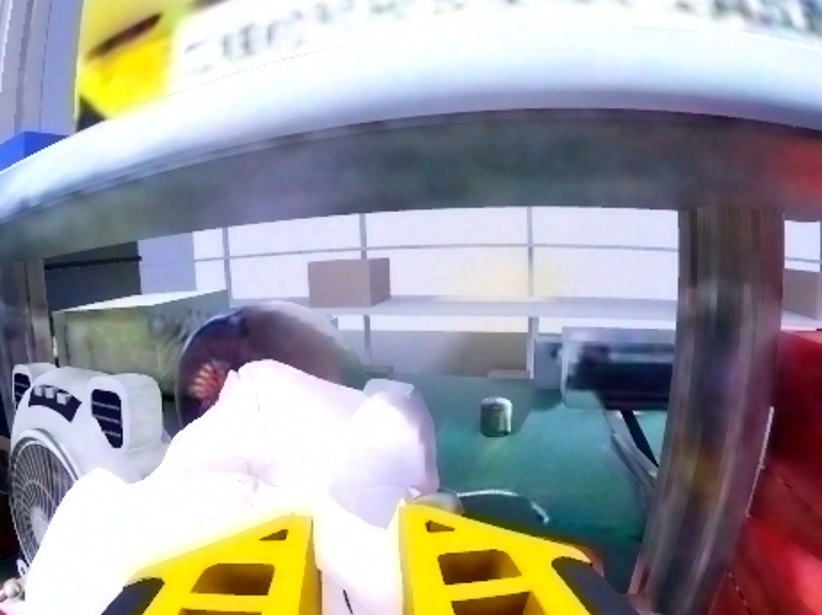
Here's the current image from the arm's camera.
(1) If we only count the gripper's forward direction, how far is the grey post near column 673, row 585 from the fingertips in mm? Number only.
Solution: 100
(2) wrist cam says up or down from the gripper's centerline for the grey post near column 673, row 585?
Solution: down
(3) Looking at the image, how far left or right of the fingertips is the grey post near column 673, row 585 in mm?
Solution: 242 right
